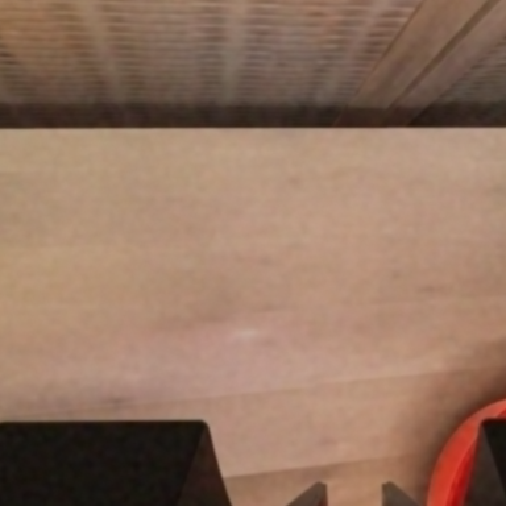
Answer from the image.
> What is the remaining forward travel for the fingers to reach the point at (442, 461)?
In the pointing direction, the distance still to close between the jaws and the point at (442, 461) is 9.3 centimetres.
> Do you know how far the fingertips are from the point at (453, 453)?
From the end effector fingertips to the point at (453, 453) it is 12.6 centimetres.
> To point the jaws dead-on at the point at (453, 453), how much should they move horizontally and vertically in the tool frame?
In the gripper's own frame, pointing the fingers straight at the point at (453, 453) calls for a shift of 4.3 centimetres right and 8.1 centimetres down.
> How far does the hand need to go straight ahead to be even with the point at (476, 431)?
Along the tool axis, the point at (476, 431) sits beyond the tool tip by 8.7 centimetres.
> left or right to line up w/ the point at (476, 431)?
Relative to my fingers, the point at (476, 431) is on my right.
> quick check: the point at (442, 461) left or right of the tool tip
Compared with the jaws, the point at (442, 461) is off to the right.
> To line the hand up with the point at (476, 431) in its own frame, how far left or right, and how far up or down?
To center the point at (476, 431) on the tool axis, the gripper moves 5.1 centimetres right and 6.8 centimetres down.
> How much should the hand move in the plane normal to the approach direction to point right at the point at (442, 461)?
The in-plane displacement from the gripper axis to the point at (442, 461) amounts to 4.0 centimetres right and 9.3 centimetres down.
